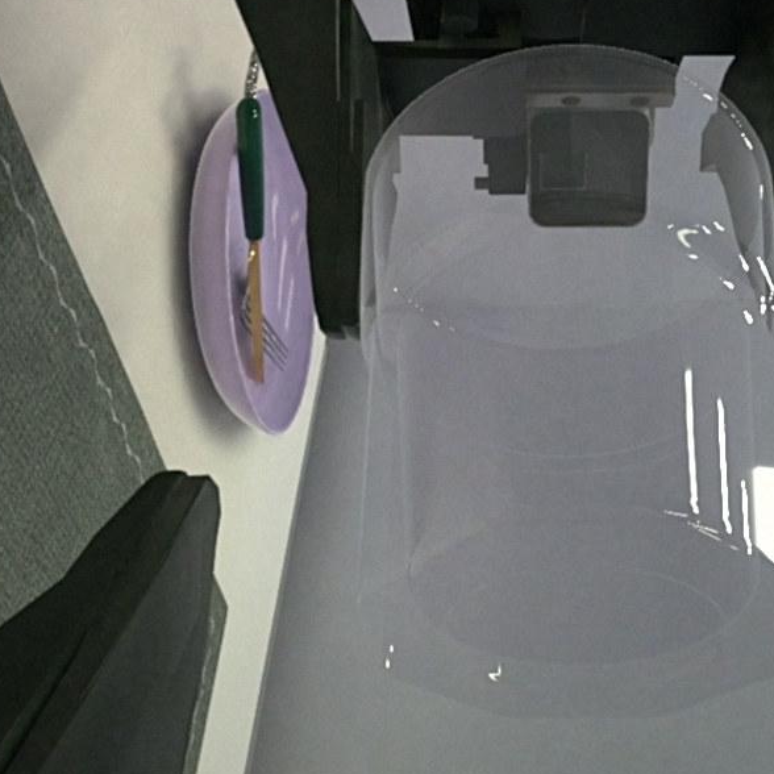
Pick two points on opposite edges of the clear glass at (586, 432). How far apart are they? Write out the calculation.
Real span ≈ 11.1 cm
Edge pixels: (586, 45), (586, 718)
Span in pixels = 718 - 45 = 673 px
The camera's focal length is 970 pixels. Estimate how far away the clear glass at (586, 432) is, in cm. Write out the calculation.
Depth = focal length · real span / span in pixels = 970 · 11.1 / 673 = 16.0 cm
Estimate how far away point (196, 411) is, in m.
0.510
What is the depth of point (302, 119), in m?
0.191
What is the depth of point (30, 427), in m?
0.334
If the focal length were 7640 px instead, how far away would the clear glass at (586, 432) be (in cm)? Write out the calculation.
Depth = focal length · real span / span in pixels = 7640 · 11.1 / 673 = 126.0 cm
